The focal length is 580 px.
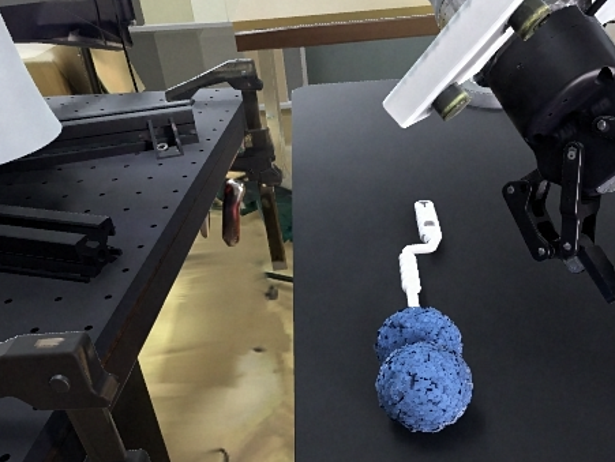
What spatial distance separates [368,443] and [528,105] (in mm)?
235

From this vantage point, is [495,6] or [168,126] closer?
[495,6]

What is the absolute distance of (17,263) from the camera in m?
0.407

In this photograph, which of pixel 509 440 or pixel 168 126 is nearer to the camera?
pixel 509 440

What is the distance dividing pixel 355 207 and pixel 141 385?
12.00 inches

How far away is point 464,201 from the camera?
2.142ft

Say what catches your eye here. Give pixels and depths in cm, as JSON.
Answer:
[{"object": "brush", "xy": [434, 385], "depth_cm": 34.0}]

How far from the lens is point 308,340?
46.5cm

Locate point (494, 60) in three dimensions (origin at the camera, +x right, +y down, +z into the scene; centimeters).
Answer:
(12.0, -10.8, 36.9)

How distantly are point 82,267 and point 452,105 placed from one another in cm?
25.2

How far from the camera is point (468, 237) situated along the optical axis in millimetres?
581

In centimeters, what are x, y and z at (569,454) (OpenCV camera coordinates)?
(16.5, 14.1, 33.8)

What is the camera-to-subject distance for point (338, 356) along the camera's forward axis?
0.444m

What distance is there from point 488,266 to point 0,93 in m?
0.415

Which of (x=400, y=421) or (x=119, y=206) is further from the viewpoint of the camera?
(x=119, y=206)

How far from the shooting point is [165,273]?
42.8 cm

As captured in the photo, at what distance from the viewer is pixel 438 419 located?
0.345 metres

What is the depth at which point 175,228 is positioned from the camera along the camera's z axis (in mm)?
459
